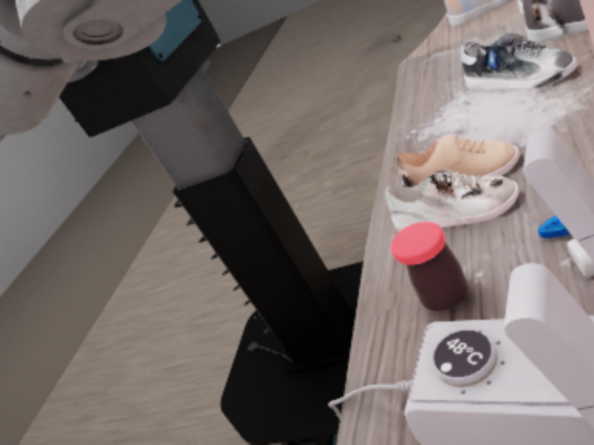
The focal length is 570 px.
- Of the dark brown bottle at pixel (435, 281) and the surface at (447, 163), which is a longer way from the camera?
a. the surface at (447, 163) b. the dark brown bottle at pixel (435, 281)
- a
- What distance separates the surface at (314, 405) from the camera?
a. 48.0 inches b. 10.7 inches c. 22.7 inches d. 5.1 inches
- a
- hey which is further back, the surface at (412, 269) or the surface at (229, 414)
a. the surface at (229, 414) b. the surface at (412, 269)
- a
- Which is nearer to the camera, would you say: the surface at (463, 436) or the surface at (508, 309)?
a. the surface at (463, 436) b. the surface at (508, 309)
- b
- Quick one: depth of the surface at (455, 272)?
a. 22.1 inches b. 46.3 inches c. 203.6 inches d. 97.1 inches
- a
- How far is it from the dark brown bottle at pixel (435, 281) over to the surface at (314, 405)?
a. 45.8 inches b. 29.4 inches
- b
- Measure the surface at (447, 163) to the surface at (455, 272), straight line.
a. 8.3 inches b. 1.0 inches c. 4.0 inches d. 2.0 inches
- a
